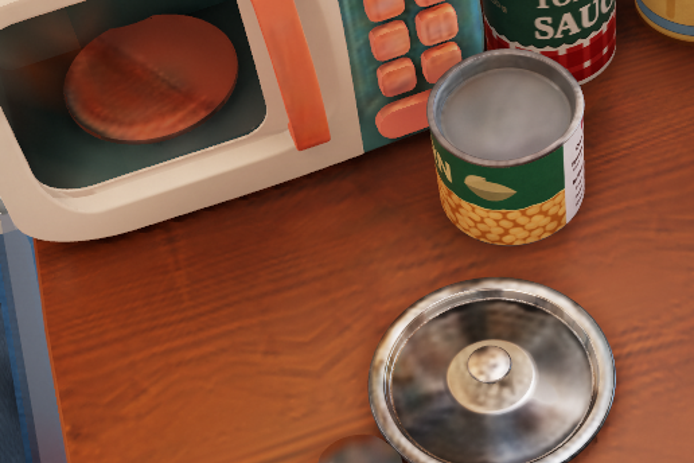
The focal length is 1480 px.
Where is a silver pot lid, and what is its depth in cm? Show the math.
Location: (506, 366)
Opposite edges: (368, 380), (615, 380)
Span in pixels = 615 - 368 = 247 px
Physical span: about 10.0 cm
Distance from the camera = focal length * physical span / span in pixels = 1480 * 10.0 / 247 = 59.9 cm
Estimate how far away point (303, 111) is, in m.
0.630
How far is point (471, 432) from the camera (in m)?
0.587
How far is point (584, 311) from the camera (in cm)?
61.6
